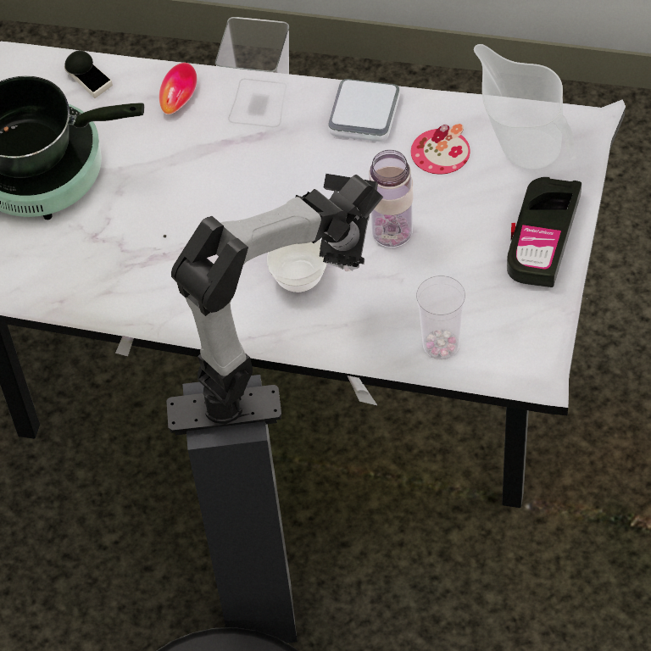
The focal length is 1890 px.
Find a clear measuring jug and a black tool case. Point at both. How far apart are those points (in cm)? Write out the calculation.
Clear measuring jug: pixel (520, 128), depth ≈ 350.6 cm
Black tool case: pixel (542, 220), depth ≈ 351.0 cm
Gap in the image plane ≈ 17.6 cm
Depth gap = 351.0 − 350.6 = 0.4 cm
Distance = √(gap in the image plane² + depth gap²) = √(17.6² + 0.4²) = 17.6 cm
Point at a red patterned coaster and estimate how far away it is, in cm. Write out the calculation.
Location: (442, 153)
Opposite edges: (412, 159), (467, 142)
Apparent size = √((467 − 412)² + (159 − 142)²) = 58 px
Physical size ≈ 11.4 cm
Depth = focal length × physical size / apparent size = 1890 × 11.4 / 58 = 371.5 cm
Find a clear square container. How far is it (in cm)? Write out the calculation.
Location: (250, 65)
Opposite edges: (247, 127), (257, 19)
Apparent size = √((257 − 247)² + (127 − 19)²) = 108 px
Physical size ≈ 21.0 cm
Depth = focal length × physical size / apparent size = 1890 × 21.0 / 108 = 367.5 cm
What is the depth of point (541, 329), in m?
3.42
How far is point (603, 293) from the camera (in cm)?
443.7
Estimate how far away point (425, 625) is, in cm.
396.6
